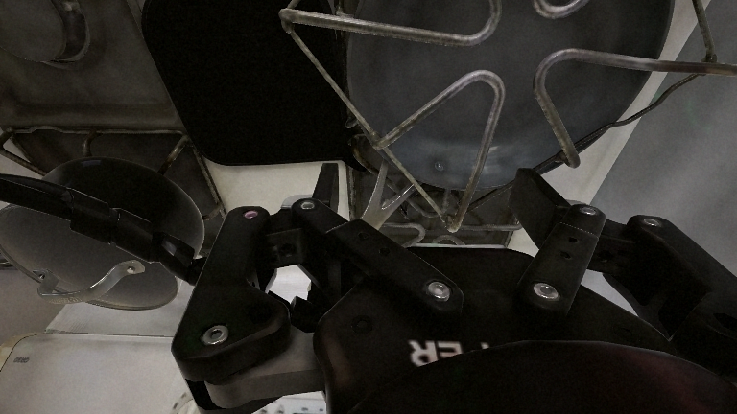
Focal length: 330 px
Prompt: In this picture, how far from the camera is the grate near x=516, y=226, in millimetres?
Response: 396 millimetres.

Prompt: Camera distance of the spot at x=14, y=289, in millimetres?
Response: 814 millimetres.

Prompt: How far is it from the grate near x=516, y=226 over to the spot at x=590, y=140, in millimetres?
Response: 155 millimetres.

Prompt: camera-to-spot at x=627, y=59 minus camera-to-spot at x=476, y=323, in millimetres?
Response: 118 millimetres.

